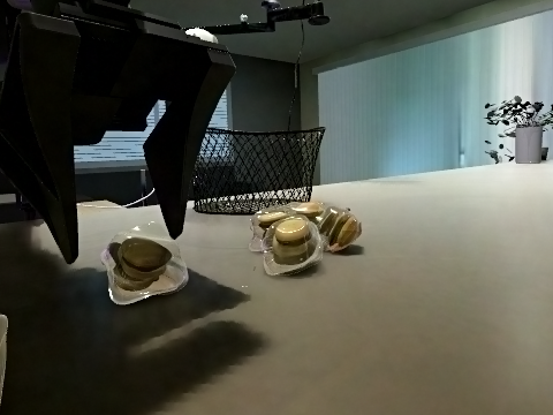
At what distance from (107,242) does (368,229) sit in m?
0.239

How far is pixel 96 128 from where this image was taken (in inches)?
9.11

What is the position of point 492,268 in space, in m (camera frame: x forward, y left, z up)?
(0.228, -0.136, -0.037)

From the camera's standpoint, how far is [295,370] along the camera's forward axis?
132 millimetres

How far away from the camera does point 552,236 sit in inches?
11.65

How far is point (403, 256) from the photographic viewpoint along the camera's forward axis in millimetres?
258

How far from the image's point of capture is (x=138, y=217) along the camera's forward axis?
45.7 centimetres

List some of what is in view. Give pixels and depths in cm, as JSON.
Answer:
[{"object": "clear packet", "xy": [158, 262], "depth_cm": 20.4}, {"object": "black basket", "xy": [212, 211], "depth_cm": 45.3}]

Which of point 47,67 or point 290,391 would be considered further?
point 47,67

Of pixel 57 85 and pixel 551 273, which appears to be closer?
pixel 57 85

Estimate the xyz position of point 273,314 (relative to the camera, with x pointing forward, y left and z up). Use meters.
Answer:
(0.177, 0.001, -0.050)

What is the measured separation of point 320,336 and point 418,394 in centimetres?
4.6

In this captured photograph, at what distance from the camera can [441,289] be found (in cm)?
19.8

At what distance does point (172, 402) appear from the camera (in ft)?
0.389

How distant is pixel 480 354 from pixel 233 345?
9.4cm

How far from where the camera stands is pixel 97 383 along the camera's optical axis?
130 mm

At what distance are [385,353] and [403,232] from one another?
8.10 inches

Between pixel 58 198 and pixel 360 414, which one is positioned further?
pixel 58 198
